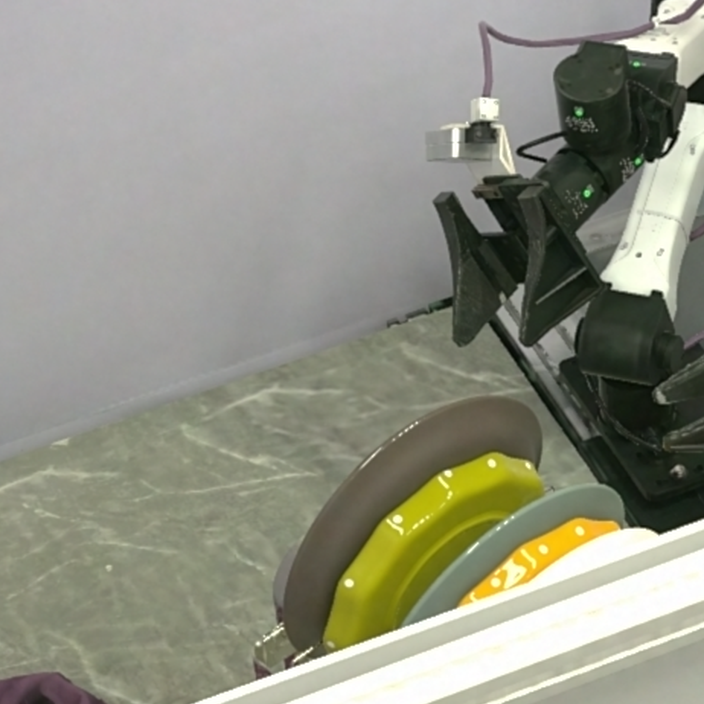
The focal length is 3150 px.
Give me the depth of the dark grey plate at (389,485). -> 2.09 meters.
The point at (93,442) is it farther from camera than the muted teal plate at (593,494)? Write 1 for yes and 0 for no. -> 1
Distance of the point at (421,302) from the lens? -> 3.06 meters.
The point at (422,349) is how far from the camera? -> 2.96 meters.
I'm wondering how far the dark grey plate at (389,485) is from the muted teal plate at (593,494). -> 0.14 meters.
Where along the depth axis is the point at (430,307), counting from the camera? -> 3.02 meters.
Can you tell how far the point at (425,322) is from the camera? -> 2.99 meters.
